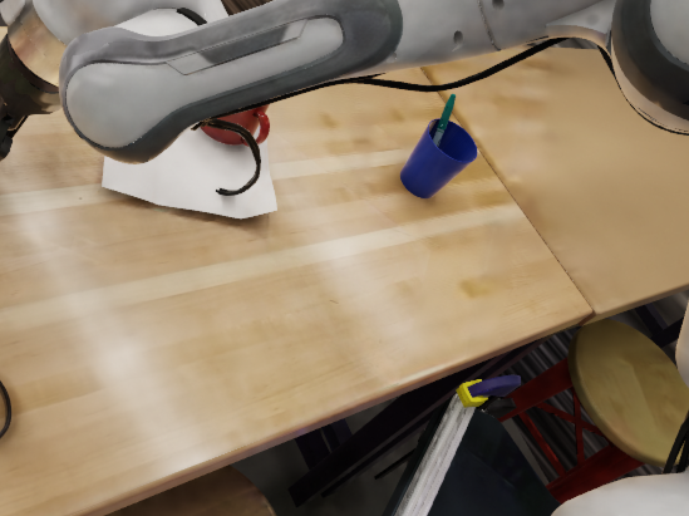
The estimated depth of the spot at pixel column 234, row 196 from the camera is 33.3 inches.
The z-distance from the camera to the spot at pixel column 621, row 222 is 49.0 inches.
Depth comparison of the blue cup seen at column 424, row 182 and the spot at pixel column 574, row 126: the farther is the spot at pixel column 574, row 126.
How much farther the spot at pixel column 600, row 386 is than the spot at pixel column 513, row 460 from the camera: 23.0 inches.
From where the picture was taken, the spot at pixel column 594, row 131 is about 55.1 inches away.
